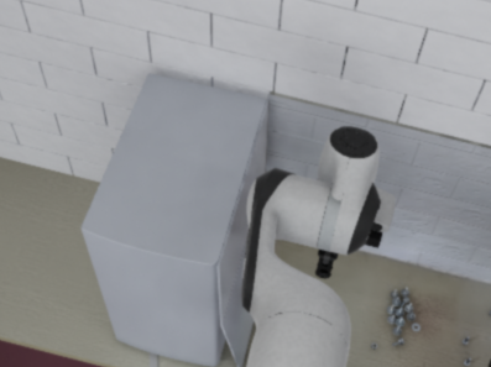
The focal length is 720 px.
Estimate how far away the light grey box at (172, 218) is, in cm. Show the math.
Real size ≈ 22.3 cm
Opposite edges: (90, 204), (228, 228)
Size in the image = √((228 - 90)² + (228 - 204)²) = 140 px
Depth = focal length × real size / size in the image = 720 × 22.3 / 140 = 114.7 cm
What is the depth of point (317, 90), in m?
1.270
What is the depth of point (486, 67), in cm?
113.8
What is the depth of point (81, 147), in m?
1.590
